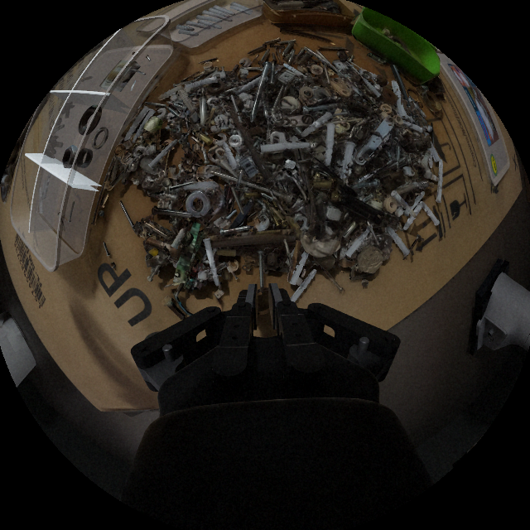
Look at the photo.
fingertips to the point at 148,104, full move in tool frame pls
In the end effector's own frame, reaching the point at 148,104 takes a move of 117 millimetres to the left, 192 millimetres up and 21 millimetres forward.
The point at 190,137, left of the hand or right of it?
The point at 190,137 lies to the gripper's left.
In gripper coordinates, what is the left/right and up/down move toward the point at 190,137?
The in-plane displacement from the gripper axis to the point at 190,137 amounts to 64 millimetres to the left and 140 millimetres up.
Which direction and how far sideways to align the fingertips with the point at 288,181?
The lateral offset of the point at 288,181 from the gripper fingertips is 23 millimetres to the right.
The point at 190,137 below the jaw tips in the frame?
No.
